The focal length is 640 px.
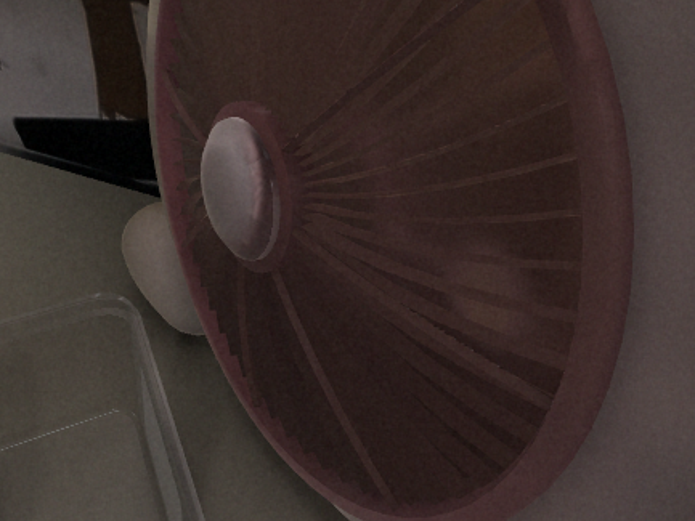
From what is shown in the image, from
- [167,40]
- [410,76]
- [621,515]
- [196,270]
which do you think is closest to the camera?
[621,515]

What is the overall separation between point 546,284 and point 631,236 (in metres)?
0.039

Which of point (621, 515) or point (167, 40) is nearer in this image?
point (621, 515)

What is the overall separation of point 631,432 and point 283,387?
0.121m

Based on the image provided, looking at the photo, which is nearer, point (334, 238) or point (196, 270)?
point (334, 238)

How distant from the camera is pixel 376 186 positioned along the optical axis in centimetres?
18.2

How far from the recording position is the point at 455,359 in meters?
0.150

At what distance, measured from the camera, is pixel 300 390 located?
0.680 ft

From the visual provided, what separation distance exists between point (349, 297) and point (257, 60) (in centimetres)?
7.1

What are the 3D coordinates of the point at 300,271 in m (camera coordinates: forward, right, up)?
(0.181, -0.014, -0.002)

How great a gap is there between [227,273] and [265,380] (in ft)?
0.140

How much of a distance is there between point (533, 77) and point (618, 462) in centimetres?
7.9

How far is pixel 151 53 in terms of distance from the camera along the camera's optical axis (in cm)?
26.8

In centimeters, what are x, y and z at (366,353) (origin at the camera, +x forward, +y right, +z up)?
(17.5, 0.4, -2.4)

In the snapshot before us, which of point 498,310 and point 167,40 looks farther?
point 167,40

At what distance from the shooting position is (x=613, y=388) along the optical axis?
128 mm

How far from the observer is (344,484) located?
0.700 ft

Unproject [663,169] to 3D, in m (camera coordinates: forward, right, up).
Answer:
(0.109, 0.052, 0.016)

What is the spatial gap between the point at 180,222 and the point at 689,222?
21.2cm

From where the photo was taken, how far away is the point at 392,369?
166 mm

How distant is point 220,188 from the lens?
180 millimetres

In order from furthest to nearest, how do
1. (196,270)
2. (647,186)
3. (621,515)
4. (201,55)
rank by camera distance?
(196,270) > (201,55) > (621,515) > (647,186)

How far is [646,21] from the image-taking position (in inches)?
4.09
